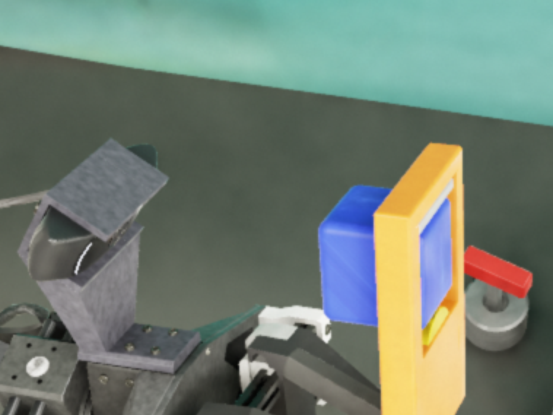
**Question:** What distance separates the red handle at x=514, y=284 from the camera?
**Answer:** Depth: 97.8cm.

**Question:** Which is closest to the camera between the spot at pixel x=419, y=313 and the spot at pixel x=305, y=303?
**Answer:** The spot at pixel x=419, y=313 is nearer.

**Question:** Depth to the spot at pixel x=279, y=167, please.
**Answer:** It's 113.3cm away.

